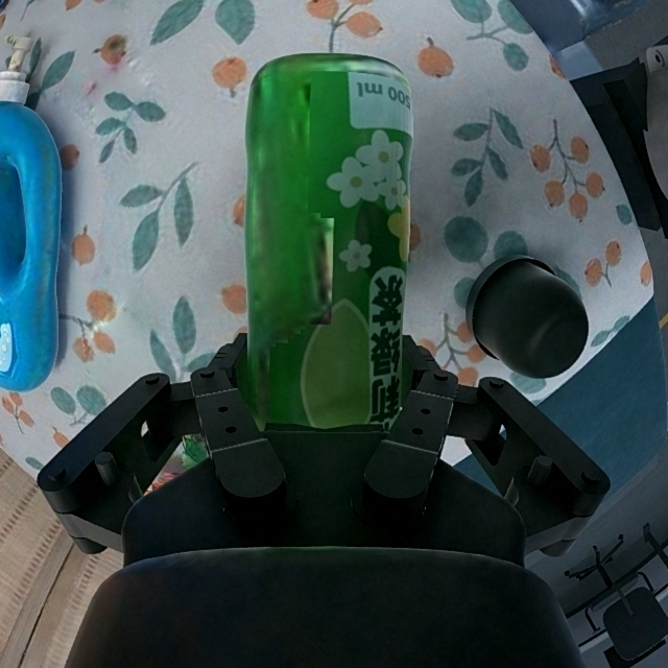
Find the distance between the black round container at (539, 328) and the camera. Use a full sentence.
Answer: Along the camera's viewing axis, the black round container at (539, 328) is 183 mm out.
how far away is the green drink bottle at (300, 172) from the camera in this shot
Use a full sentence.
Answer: Looking through the camera, the green drink bottle at (300, 172) is about 98 mm away.
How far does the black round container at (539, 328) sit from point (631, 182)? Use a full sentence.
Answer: The actual distance between point (631, 182) and the black round container at (539, 328) is close to 221 mm.
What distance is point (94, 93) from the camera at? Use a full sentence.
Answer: In this image, the depth of point (94, 93) is roughly 168 mm.
